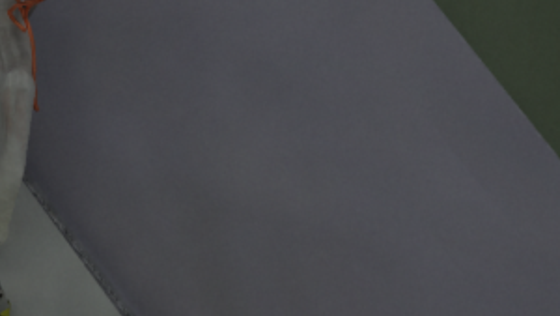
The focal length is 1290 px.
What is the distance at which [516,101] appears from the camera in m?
1.72

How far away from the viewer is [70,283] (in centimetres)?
234.2

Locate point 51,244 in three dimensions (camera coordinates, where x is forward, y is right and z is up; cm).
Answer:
(236.1, -42.2, -15.8)

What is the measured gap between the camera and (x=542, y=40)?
1.65m

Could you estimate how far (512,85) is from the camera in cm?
171.0

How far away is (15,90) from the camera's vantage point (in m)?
2.01

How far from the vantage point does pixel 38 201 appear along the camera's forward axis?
2412 mm

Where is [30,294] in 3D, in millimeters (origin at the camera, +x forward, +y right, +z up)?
(2289, -446, -244)

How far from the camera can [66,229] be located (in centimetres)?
241.4

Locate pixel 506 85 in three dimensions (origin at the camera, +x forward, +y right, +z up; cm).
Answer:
(171.5, 30.0, 9.6)

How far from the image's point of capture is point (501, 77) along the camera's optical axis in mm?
1716

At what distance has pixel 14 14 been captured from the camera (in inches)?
81.88
